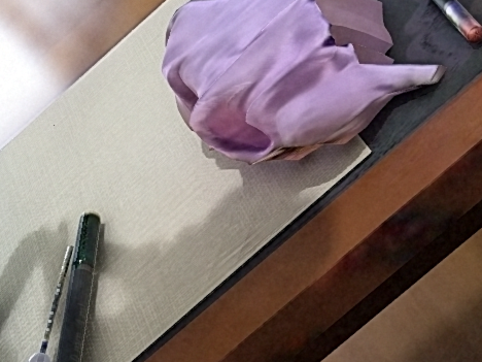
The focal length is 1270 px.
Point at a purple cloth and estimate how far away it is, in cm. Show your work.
Pixel: (305, 35)
Edges: (175, 98), (391, 38)
Size in the image = √((391 - 175)² + (98 - 38)²) = 224 px
True size ≈ 12.9 cm
Distance from the camera = focal length × true size / size in the image = 1270 × 12.9 / 224 = 73.1 cm
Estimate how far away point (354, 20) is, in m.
0.717
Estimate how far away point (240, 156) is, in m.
0.700
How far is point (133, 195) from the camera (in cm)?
79.5
